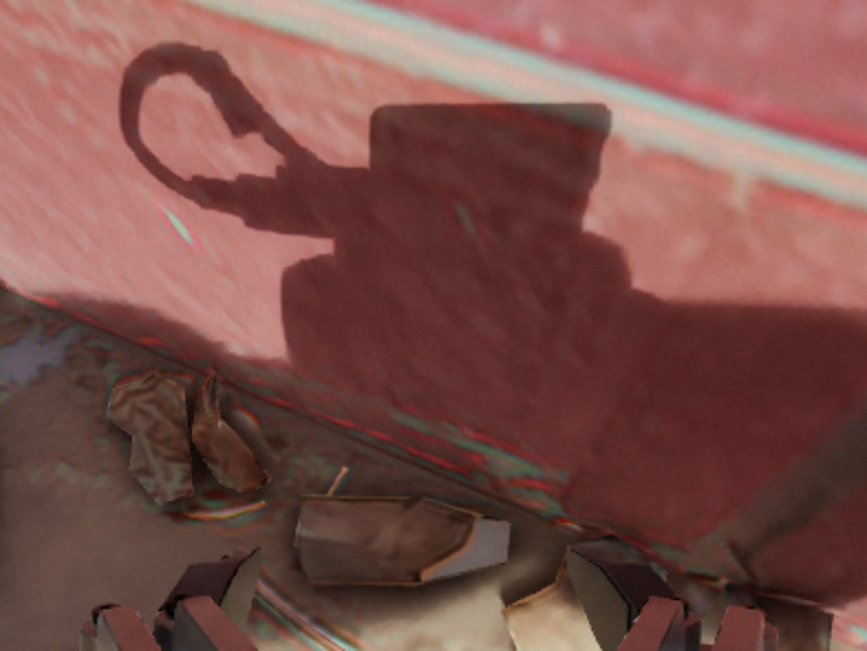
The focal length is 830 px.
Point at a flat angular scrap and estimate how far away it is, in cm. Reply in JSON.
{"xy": [362, 539], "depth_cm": 28.4}
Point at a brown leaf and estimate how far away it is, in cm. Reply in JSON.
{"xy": [166, 451], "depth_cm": 29.9}
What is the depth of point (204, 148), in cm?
19.4
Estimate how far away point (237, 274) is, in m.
0.240
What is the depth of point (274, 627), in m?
0.279
